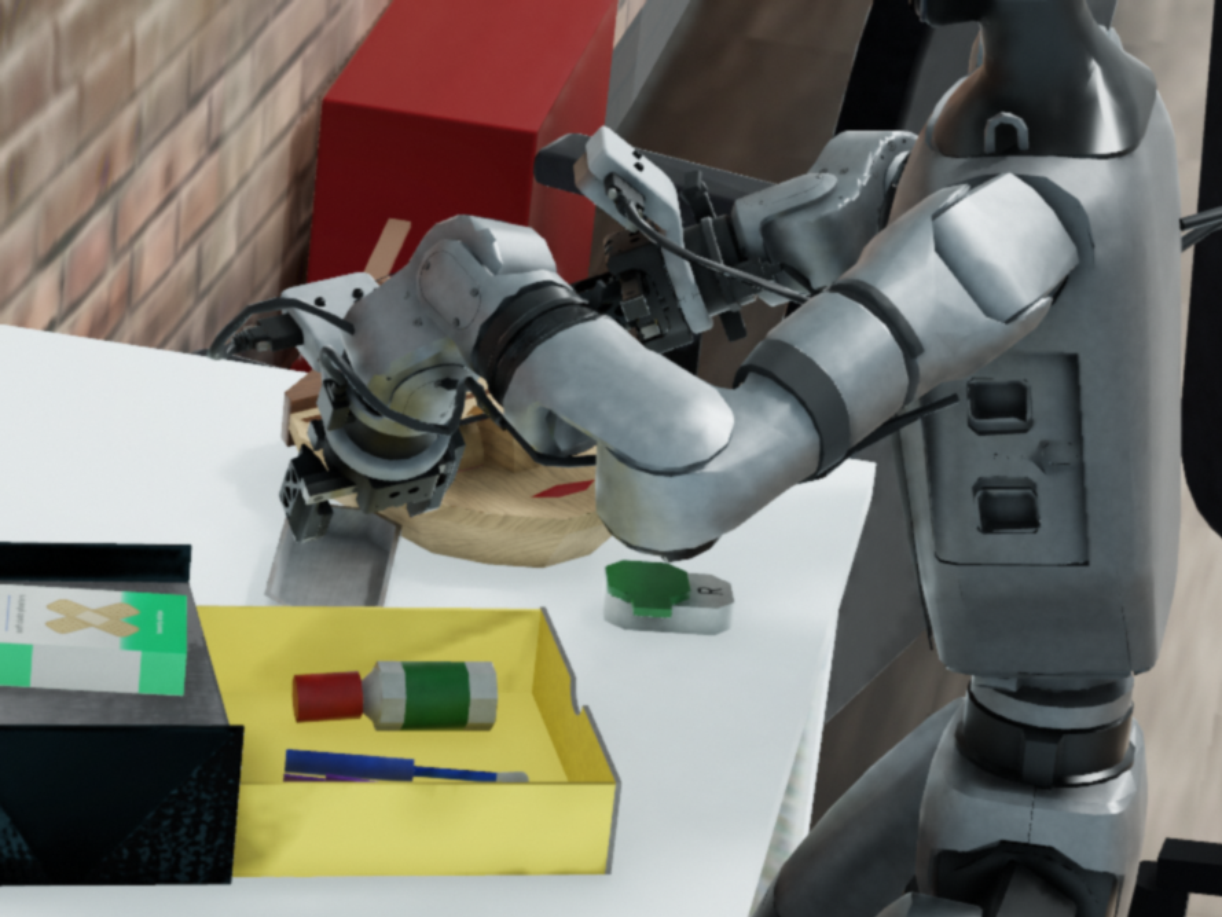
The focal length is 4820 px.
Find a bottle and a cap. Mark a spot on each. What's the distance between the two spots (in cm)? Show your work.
Bottle: at (462, 696), depth: about 237.9 cm
Cap: at (338, 697), depth: about 236.7 cm
Gap in the image plane: about 6.0 cm
Depth gap = 237.9 - 236.7 = 1.2 cm
Straight-line distance = sqrt(gap in the image plane^2 + depth gap^2) = sqrt(6.0^2 + 1.2^2) = 6.1 cm
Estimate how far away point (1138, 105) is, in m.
2.371
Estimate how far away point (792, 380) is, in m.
2.187
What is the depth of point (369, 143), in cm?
391.2
